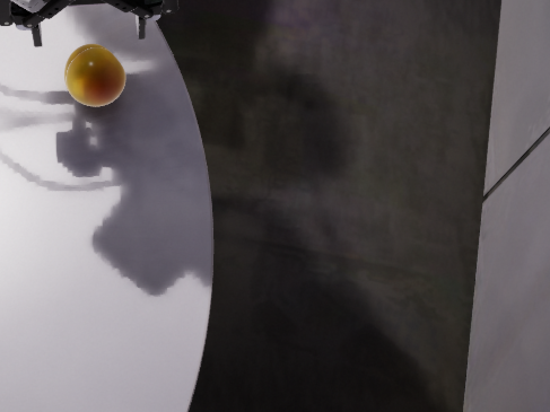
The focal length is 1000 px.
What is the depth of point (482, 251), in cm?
165.8
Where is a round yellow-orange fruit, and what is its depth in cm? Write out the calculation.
Position in the image: (105, 80)
Endpoints: (71, 53), (116, 98)
Size in pixels = √((116 − 71)² + (98 − 53)²) = 64 px
True size ≈ 6.0 cm
Distance = focal length × true size / size in pixels = 1000 × 6.0 / 64 = 93.8 cm
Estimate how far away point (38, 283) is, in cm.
90.2
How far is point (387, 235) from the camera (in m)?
1.705
